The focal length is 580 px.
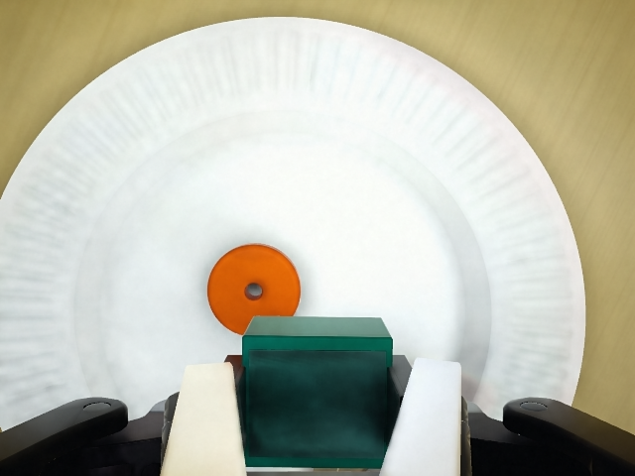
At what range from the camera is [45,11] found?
22.7 centimetres

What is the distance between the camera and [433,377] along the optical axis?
0.113m

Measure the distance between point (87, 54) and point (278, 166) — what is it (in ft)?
0.284

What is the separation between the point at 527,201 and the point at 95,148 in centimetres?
16.2

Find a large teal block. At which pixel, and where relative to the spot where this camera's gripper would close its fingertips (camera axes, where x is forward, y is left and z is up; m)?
(317, 401), offset (-0.015, 0.000, 0.001)

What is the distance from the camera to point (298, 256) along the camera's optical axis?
234mm

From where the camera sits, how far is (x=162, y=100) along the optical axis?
21.6 centimetres

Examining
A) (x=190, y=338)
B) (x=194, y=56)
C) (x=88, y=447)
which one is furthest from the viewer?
(x=190, y=338)

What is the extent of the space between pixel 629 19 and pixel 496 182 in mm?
88

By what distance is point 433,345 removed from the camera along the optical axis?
0.237 metres

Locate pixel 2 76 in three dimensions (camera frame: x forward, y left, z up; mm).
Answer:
(229, 124, 63)

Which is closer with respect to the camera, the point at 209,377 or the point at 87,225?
the point at 209,377

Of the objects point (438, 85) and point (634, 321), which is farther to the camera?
point (634, 321)

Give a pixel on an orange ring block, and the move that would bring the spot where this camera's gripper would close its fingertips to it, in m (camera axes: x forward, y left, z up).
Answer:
(236,275), offset (0.051, 0.031, 0.030)

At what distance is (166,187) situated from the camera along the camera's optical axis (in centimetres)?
23.1

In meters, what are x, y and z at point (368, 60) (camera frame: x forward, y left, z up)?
(0.214, -0.019, 0.065)

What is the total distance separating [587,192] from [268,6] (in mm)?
148

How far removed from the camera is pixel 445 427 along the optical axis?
0.289 feet

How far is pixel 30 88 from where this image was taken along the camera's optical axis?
0.229m
